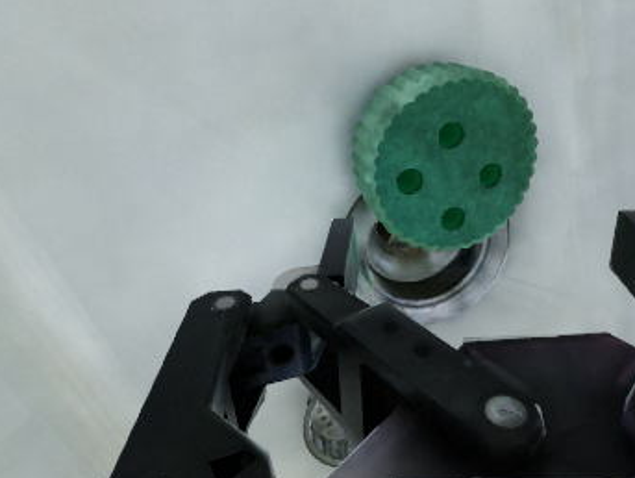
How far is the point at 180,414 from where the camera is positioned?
88 millimetres

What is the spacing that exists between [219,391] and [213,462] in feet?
0.06

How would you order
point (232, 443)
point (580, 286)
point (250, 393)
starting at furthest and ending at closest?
point (580, 286)
point (250, 393)
point (232, 443)

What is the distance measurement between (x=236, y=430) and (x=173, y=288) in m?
0.21

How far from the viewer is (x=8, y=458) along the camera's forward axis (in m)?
0.24

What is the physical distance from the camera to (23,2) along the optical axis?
222 mm

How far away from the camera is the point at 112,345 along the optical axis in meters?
0.29

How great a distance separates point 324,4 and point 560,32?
13.5cm

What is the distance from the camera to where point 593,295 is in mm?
327

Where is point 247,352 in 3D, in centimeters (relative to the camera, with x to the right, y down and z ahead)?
(-1.4, 2.5, 11.5)

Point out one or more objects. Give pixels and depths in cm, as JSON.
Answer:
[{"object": "green scalloped disc", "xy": [437, 191], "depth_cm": 24.4}]

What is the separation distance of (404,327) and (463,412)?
2.2cm

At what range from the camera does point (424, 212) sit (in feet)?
0.81

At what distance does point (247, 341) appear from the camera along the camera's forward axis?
0.11 m

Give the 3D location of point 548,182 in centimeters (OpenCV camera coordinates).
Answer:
(15.1, -3.7, 29.0)

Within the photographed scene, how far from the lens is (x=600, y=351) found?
89 mm

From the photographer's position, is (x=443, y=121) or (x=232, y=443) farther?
(x=443, y=121)
